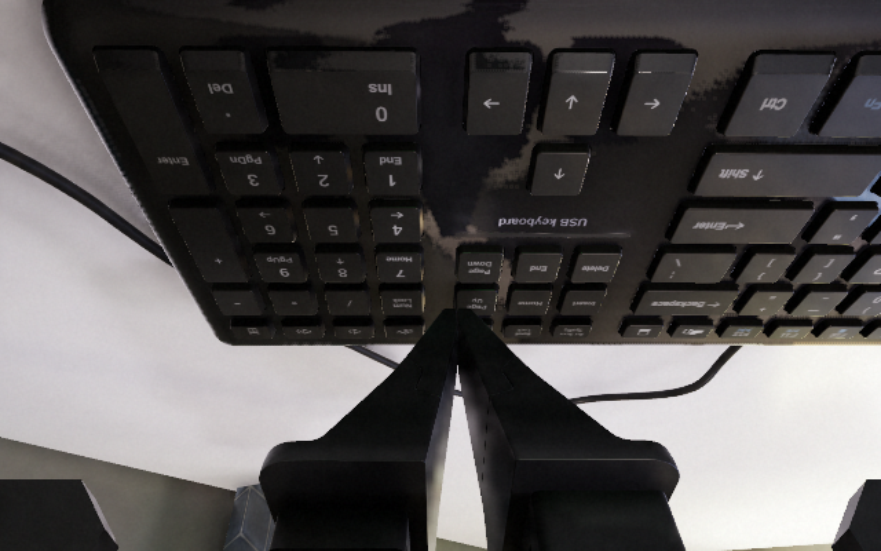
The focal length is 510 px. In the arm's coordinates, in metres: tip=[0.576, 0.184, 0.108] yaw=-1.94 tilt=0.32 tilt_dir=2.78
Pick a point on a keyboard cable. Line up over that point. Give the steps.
Keyboard cable: at (24, 164)
Spot straight below the gripper: (456, 266)
Error right in the image ≈ -0.117 m
Error up in the image ≈ 0.040 m
Image right, in the arm's axes = (cos(yaw), sin(yaw)) = (cos(-1.94), sin(-1.94)) = (-0.361, -0.933)
Image up, in the arm's axes = (-sin(yaw), cos(yaw)) = (0.933, -0.361)
Move = error right × image right + error up × image up = -0.117 × (-0.361, -0.933) + 0.040 × (0.933, -0.361) = (0.080, 0.095) m
New position = tip + move = (0.576, 0.184) + (0.080, 0.095) = (0.656, 0.279) m
Distance to move = √(0.080² + 0.095²) = 0.124 m
Lined up to begin with (within 0.02 m)? 0.124 ≥ 0.02, so no
